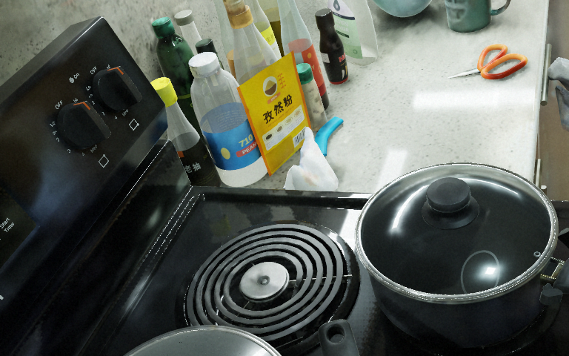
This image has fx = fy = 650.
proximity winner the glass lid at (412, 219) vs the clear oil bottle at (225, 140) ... glass lid
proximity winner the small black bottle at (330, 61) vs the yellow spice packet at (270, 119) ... yellow spice packet
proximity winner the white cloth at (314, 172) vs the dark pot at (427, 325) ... dark pot
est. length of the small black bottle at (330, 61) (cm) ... 14.2
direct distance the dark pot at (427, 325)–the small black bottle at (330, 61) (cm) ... 66.3
